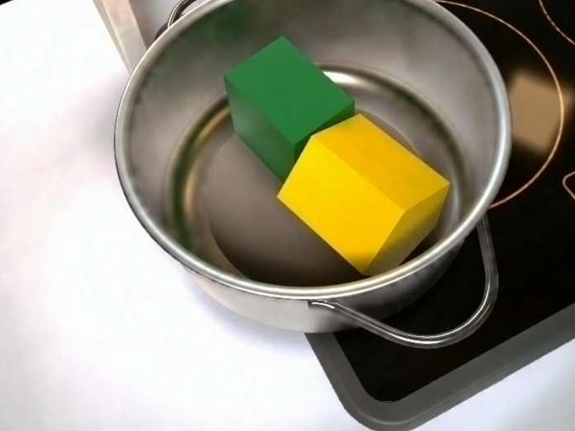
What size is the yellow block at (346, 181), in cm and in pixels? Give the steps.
Actual size ≈ 5.1 cm
Edges: (303, 149), (422, 240)
Size in the image = √((422 - 303)² + (240 - 149)²) = 150 px
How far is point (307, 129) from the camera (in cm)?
23.0
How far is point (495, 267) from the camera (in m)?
0.198
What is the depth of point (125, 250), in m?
0.262
